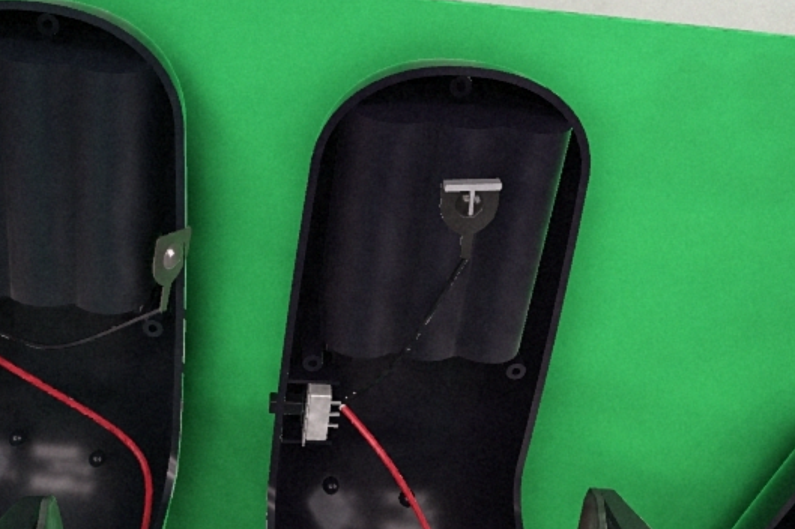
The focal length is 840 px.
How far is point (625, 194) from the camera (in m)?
0.19
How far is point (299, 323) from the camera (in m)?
0.18
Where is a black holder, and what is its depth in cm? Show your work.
Pixel: (466, 305)
Opposite edges: (287, 316), (553, 347)
Apparent span = √((553 - 287)² + (347 - 316)²) = 268 px
Actual span ≈ 5.8 cm
Depth = focal length × actual span / apparent span = 840 × 5.8 / 268 = 18.2 cm
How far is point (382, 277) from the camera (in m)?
0.17
